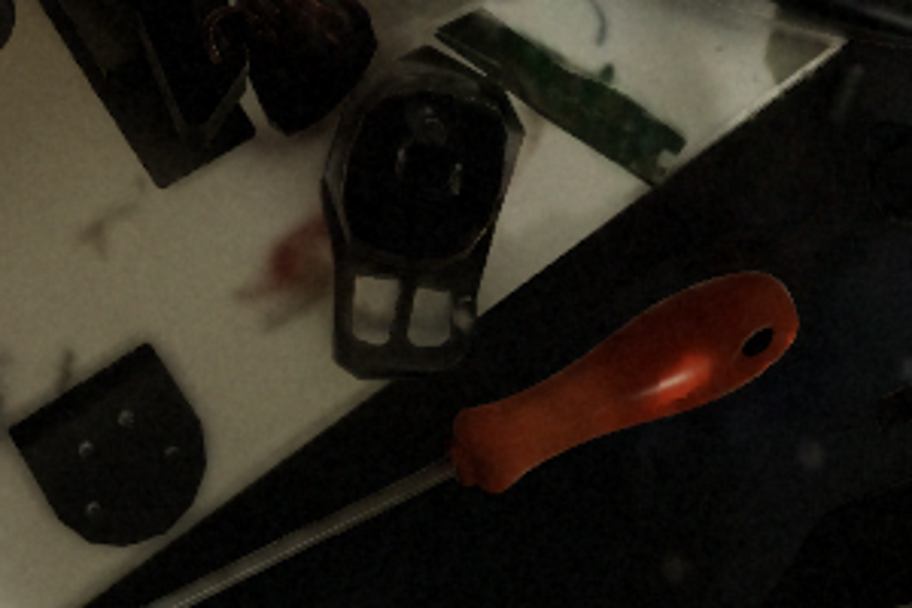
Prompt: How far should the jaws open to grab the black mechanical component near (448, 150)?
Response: It's about 4.9 centimetres across.

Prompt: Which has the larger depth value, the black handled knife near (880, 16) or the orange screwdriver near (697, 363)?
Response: The black handled knife sits farther back.

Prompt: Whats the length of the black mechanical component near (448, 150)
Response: It measures roughly 9.6 centimetres.

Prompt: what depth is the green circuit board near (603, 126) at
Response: The camera is 46.3 centimetres from the green circuit board near (603, 126).

